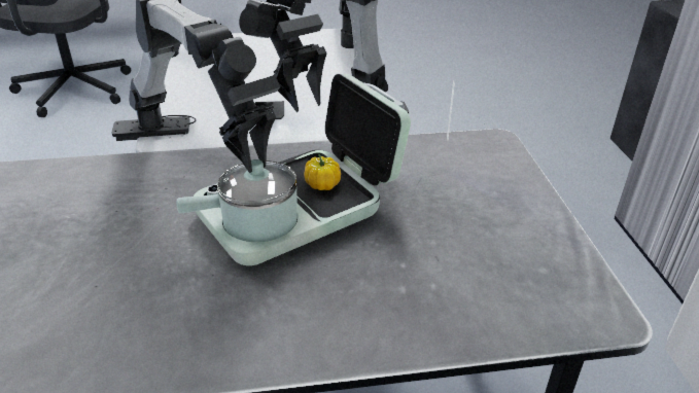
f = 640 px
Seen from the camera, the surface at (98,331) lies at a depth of 3.8 ft.
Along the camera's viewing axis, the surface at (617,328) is 3.8 ft out.
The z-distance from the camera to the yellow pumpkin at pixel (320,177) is 4.6 ft.
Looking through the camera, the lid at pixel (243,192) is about 4.0 ft away.
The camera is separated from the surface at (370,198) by 4.6 ft.
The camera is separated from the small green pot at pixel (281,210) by 4.1 ft.
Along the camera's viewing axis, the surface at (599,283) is 4.1 ft out.
